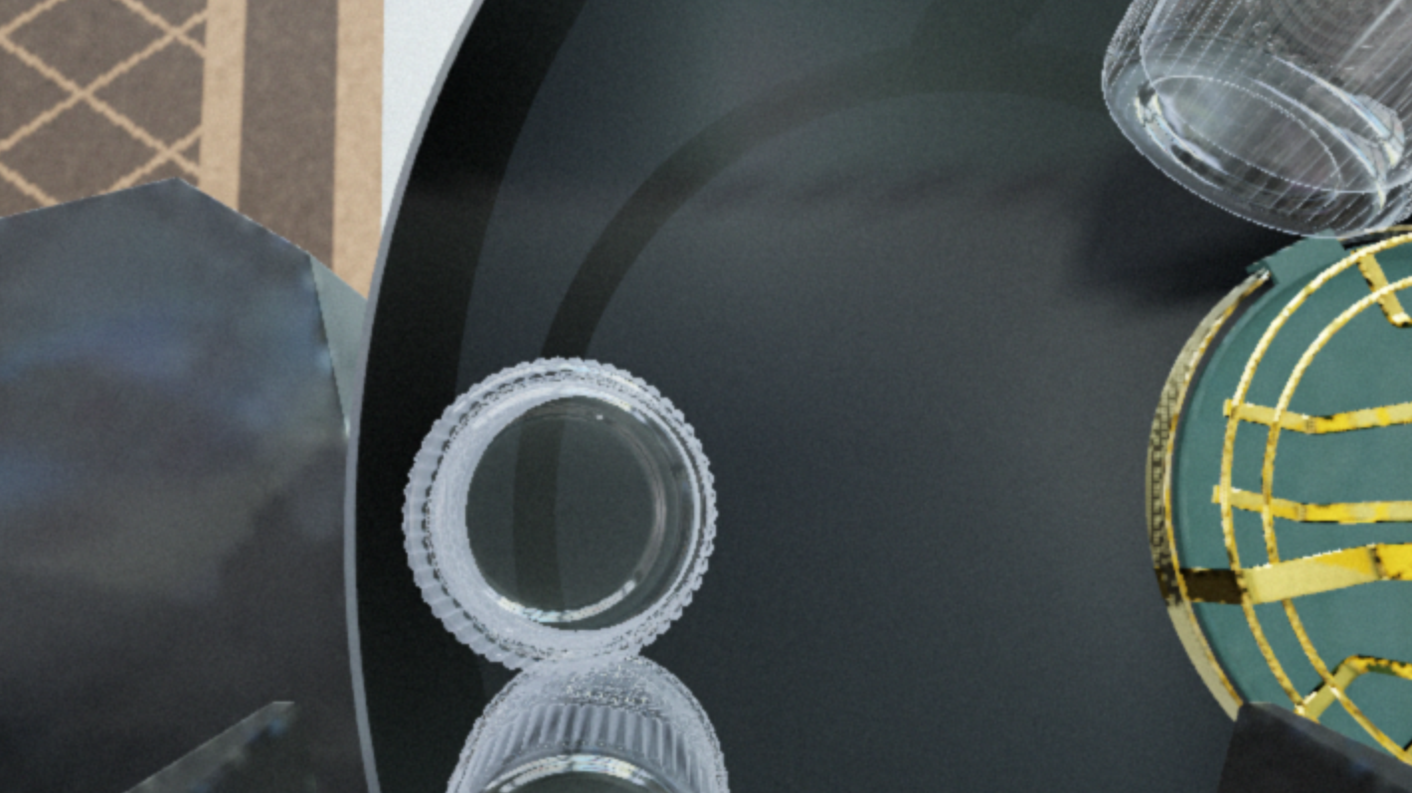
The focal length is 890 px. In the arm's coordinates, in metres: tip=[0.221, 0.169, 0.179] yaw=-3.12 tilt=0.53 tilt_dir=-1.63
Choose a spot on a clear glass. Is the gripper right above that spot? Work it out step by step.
Clear glass: at (553, 577)
Spot straight below the gripper: (680, 596)
Error right in the image ≈ -0.032 m
Error up in the image ≈ 0.011 m
Image right, in the arm's axes = (cos(yaw), sin(yaw)) = (cos(-3.12), sin(-3.12)) = (-1.000, -0.022)
Image up, in the arm's axes = (-sin(yaw), cos(yaw)) = (0.022, -1.000)
Move = error right × image right + error up × image up = -0.032 × (-1.000, -0.022) + 0.011 × (0.022, -1.000) = (0.032, -0.010) m
New position = tip + move = (0.221, 0.169) + (0.032, -0.010) = (0.253, 0.159) m
Distance to move = √(0.032² + (-0.010)²) = 0.034 m
Lined up (within 0.02 m)? 0.034 ≥ 0.02, so no
